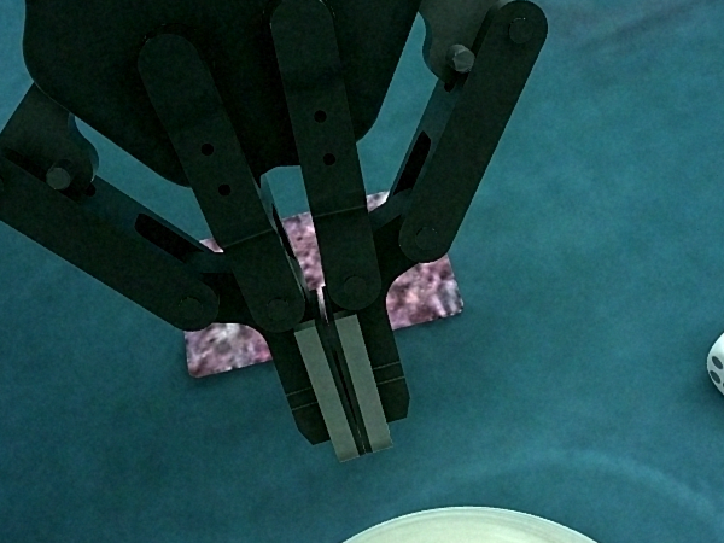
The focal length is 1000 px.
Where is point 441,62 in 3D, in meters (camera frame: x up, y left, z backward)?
(0.044, -0.017, -0.213)

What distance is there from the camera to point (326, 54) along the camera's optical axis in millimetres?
195

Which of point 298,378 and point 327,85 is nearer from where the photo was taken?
point 327,85

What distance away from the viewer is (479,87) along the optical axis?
20.8 cm

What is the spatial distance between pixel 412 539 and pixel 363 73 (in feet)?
0.31

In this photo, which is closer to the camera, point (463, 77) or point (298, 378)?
point (463, 77)

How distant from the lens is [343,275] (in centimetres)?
21.9

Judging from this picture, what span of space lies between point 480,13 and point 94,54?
79 mm

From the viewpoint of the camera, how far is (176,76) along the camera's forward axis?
0.634 feet

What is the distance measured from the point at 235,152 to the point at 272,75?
17mm

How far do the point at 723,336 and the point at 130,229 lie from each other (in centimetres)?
15.0

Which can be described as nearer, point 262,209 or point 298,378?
point 262,209

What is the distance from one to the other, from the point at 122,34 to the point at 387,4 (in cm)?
5.3

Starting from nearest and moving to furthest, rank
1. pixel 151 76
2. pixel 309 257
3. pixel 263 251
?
pixel 151 76, pixel 263 251, pixel 309 257

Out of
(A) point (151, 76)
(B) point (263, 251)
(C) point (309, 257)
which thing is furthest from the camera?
(C) point (309, 257)

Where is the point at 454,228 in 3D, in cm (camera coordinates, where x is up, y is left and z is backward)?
(0.9, -2.0, -21.8)

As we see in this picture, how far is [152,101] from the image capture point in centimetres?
19.5

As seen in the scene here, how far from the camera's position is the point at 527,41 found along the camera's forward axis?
205 mm

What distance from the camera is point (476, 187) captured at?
0.706ft

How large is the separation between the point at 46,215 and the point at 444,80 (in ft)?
0.29

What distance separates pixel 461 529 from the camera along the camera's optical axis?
0.20 meters

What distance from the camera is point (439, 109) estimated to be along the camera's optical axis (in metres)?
0.22

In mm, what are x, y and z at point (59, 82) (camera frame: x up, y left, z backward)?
(37, 60, -200)
